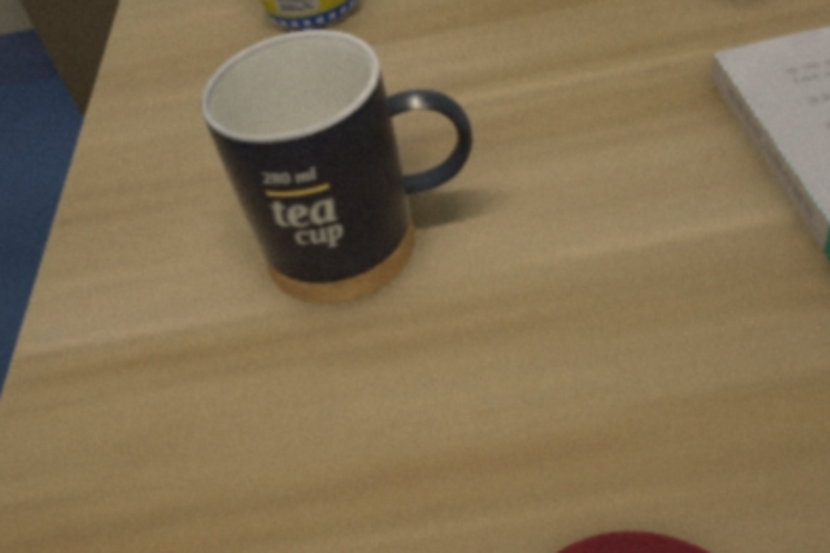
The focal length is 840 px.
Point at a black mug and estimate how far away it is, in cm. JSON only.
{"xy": [293, 182], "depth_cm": 34.4}
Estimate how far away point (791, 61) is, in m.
0.433
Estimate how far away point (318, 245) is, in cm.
37.0
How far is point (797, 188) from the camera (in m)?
0.381
